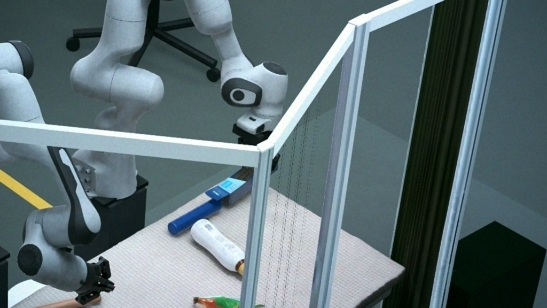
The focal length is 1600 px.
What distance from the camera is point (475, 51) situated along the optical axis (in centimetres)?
378.2

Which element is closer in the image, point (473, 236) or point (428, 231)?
point (428, 231)

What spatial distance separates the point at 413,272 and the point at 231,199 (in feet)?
1.79

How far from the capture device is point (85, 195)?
12.011 feet

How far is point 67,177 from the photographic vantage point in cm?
362.5

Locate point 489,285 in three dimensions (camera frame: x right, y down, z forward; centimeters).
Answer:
(65.3, 39.7, 483.9)

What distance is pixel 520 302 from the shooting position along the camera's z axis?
504.7 centimetres

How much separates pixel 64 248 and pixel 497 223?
5.814 feet

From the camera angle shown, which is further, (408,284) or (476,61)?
(408,284)

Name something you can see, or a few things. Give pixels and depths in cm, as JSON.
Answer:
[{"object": "white bottle", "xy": [221, 246], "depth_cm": 420.5}, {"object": "blue cookie box", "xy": [228, 192], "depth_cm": 439.7}]

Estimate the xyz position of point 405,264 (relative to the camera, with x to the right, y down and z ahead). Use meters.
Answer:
(0.358, 0.301, 4.346)

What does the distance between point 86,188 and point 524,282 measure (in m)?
1.46

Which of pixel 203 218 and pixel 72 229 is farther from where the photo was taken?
pixel 203 218

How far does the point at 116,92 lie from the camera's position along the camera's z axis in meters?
4.23

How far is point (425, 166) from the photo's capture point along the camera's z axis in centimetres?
412.5

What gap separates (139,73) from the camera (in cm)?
423.7

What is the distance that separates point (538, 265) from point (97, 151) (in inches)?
59.32

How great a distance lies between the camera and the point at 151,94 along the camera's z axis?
4.22m
